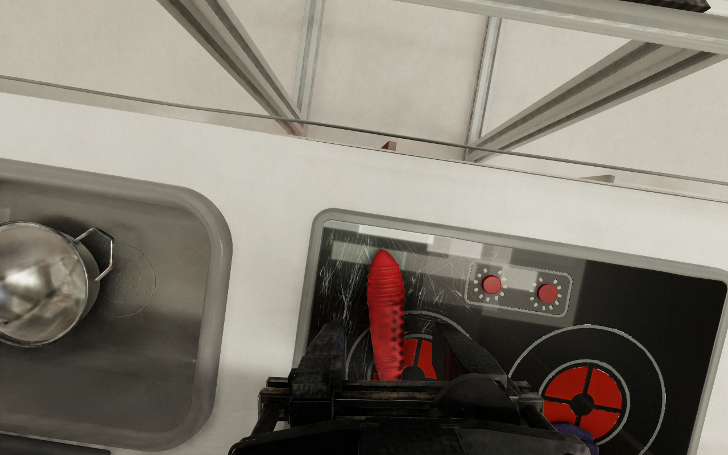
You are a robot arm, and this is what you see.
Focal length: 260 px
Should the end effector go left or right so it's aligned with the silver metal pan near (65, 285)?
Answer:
Left.
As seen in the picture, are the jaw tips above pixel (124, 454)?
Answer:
Yes.
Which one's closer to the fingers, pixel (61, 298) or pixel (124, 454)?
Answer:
Pixel (124, 454).
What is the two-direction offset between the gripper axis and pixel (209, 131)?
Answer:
Left by 0.112 m and up by 0.122 m.
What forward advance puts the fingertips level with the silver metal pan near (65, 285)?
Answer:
0.089 m.
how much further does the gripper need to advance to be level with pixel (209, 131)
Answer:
0.035 m.
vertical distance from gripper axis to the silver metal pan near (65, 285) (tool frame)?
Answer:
Up by 0.006 m.
